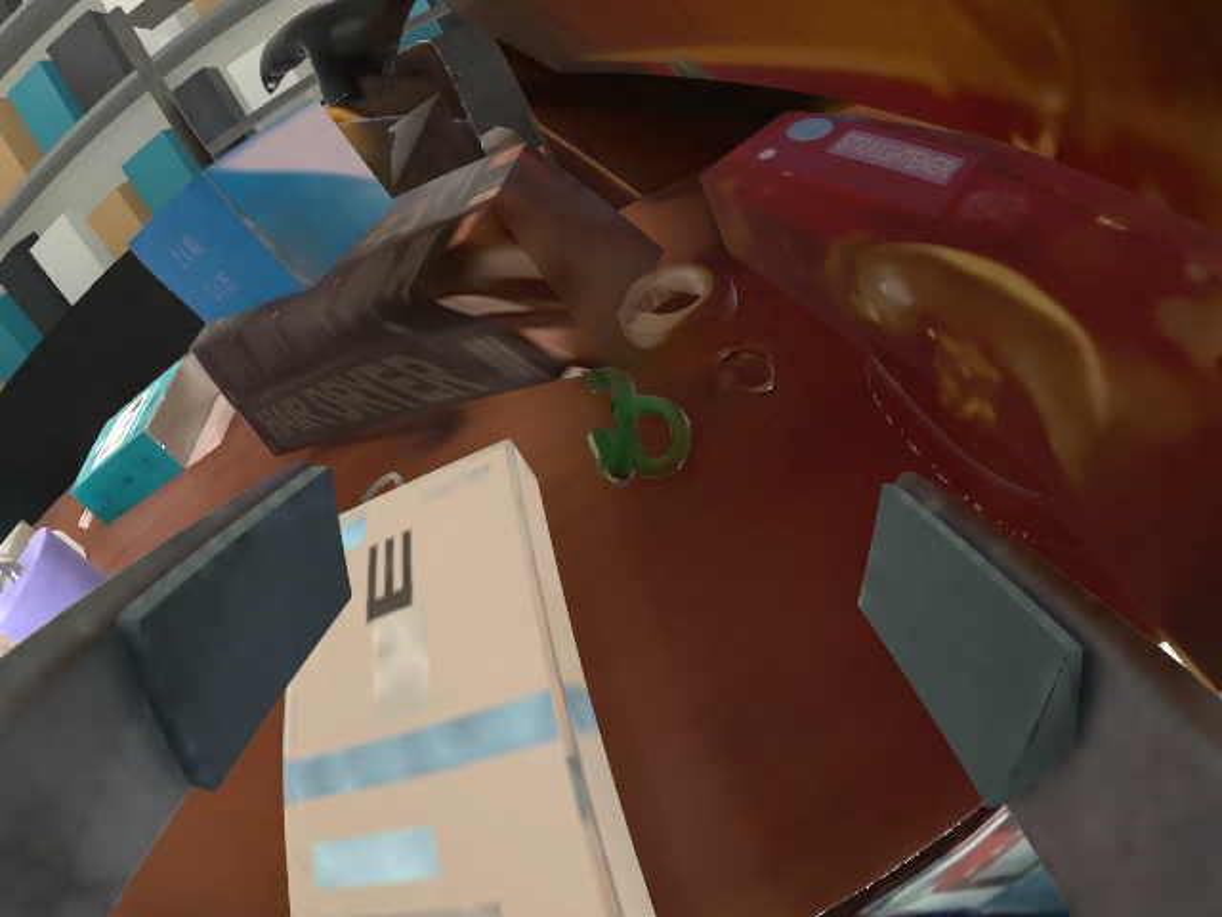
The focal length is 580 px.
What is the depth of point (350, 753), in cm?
13.8
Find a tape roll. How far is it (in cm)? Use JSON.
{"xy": [697, 316], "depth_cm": 23.0}
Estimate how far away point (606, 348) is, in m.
0.244
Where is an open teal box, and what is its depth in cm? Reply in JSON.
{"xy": [119, 467], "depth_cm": 33.3}
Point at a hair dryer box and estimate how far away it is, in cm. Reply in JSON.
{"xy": [524, 285], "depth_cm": 21.0}
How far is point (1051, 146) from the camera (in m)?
0.073
